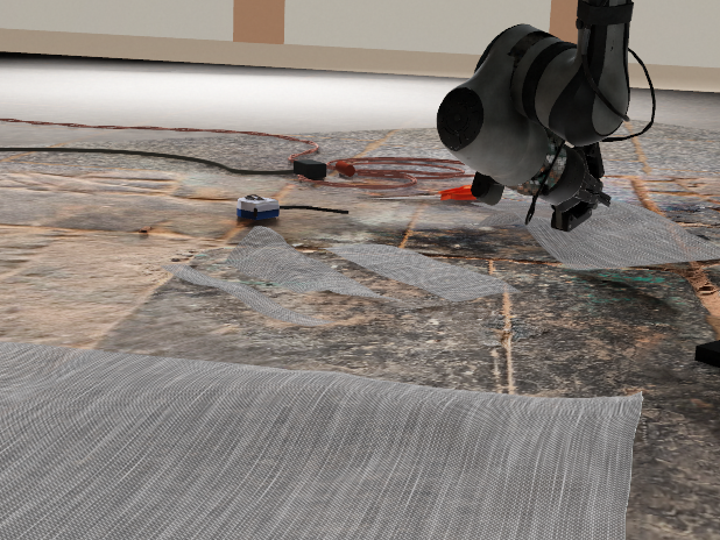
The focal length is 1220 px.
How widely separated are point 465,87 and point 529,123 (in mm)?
97

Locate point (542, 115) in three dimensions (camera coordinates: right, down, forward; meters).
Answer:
(0.204, -0.173, 1.355)

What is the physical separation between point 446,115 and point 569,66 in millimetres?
149

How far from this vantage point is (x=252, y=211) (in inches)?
70.44

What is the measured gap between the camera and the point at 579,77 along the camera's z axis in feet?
4.28

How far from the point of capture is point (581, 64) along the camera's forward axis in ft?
4.28

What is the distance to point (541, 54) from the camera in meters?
1.35

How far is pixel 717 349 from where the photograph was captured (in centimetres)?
114.9

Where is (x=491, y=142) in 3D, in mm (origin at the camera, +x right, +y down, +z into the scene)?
(147, -143, 1359)

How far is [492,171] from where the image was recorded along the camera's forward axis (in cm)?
140.6

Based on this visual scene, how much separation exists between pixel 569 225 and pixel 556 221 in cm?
1.9

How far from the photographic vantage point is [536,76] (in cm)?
134.3

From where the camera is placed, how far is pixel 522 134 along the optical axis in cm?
138.9

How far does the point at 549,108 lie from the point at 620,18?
124 mm

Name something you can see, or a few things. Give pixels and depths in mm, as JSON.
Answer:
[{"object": "gray mesh band", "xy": [424, 277], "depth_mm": 1441}, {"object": "narrow gray mesh strip", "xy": [280, 314], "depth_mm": 1271}, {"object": "small black box", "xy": [310, 171], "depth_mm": 2204}, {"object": "gray mesh offcut", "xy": [282, 269], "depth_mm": 1427}]
